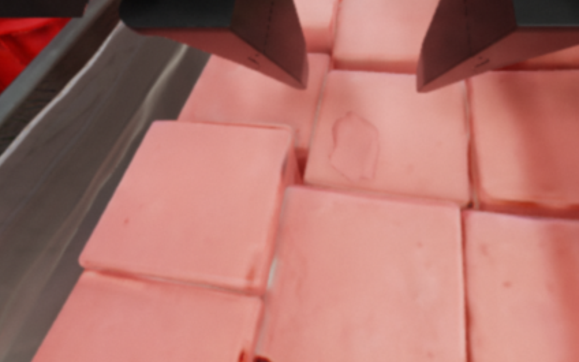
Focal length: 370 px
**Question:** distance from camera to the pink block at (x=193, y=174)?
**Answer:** Approximately 20.0 cm.

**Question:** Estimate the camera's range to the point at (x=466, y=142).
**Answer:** Approximately 20.2 cm.

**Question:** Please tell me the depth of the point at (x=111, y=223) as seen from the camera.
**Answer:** Approximately 19.1 cm.

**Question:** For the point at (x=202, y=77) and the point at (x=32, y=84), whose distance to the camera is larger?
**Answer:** The point at (x=202, y=77).

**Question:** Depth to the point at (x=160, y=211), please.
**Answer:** Approximately 19.1 cm.

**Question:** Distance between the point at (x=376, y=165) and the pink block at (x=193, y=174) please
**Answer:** Approximately 10.1 cm.

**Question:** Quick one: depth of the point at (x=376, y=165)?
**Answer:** Approximately 20.4 cm.

